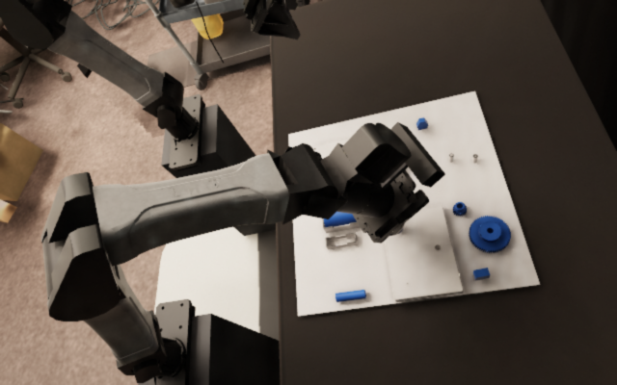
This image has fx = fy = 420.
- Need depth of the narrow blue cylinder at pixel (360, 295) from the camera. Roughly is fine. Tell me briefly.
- Approximately 68 cm.
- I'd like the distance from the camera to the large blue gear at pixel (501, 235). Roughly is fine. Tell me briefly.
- Depth: 66 cm.
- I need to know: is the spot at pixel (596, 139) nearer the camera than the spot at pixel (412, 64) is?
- Yes.
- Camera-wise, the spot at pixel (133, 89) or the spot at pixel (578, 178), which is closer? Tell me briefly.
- Should be the spot at pixel (578, 178).
